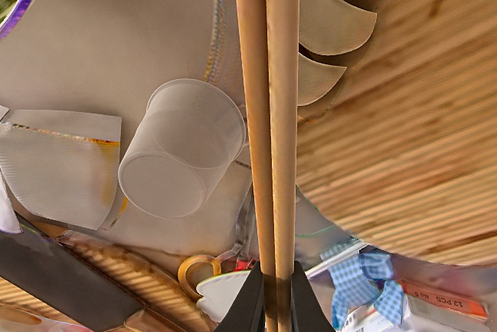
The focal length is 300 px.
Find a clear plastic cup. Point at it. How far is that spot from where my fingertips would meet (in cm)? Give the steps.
Where the fingertips would meet: pixel (277, 272), depth ≈ 11.4 cm
Clear plastic cup: pixel (175, 147), depth ≈ 15.8 cm
Forward = object depth - fingertip depth = 15.8 - 11.4 = 4.4 cm
Right of the fingertips ≈ -5.6 cm
Down from the fingertips ≈ -5.5 cm
Straight-line distance = √(forward² + right² + down²) = √(4.4² + (-5.6)² + (-5.5)²) = 9.0 cm
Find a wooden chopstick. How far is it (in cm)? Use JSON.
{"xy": [249, 30], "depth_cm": 6.0}
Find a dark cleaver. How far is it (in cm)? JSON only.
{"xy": [87, 304], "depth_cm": 34.1}
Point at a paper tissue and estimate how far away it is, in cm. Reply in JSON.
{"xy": [80, 163], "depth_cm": 22.0}
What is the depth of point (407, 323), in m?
0.294
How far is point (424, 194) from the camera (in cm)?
23.0
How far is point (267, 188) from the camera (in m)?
0.081
